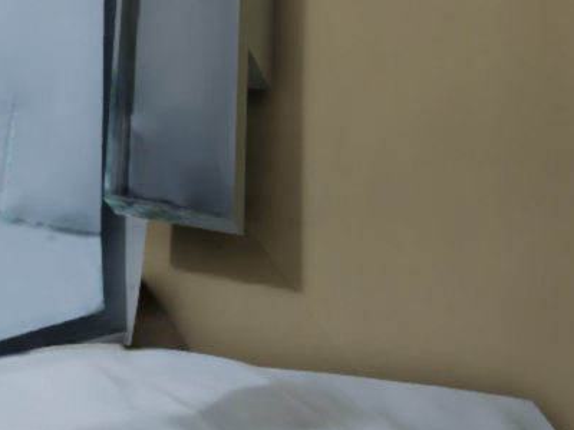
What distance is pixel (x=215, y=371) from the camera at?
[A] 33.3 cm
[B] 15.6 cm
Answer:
[A]
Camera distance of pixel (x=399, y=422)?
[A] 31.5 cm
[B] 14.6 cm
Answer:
[A]
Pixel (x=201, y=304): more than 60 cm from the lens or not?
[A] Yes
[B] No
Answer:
[B]
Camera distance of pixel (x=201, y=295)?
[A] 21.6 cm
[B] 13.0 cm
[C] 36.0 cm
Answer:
[C]
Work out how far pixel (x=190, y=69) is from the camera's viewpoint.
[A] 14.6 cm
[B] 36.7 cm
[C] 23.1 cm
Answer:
[B]
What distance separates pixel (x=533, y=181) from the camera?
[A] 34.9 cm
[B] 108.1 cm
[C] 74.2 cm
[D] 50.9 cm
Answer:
[A]
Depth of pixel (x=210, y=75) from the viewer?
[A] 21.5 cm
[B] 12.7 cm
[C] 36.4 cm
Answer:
[C]
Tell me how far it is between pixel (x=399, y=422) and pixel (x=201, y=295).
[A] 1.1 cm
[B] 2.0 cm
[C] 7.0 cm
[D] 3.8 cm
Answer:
[C]
